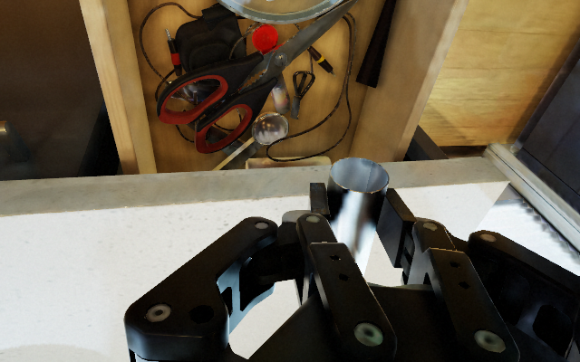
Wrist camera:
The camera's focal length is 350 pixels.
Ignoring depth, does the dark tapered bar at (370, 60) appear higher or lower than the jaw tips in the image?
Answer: higher
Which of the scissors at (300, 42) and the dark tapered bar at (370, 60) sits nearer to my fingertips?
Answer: the scissors
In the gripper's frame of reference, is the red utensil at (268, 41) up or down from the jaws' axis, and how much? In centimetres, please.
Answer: 7.3 centimeters up
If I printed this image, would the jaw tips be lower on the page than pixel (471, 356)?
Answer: no
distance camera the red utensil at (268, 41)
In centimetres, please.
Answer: 33.3 centimeters
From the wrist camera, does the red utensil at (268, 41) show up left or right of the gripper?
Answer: left
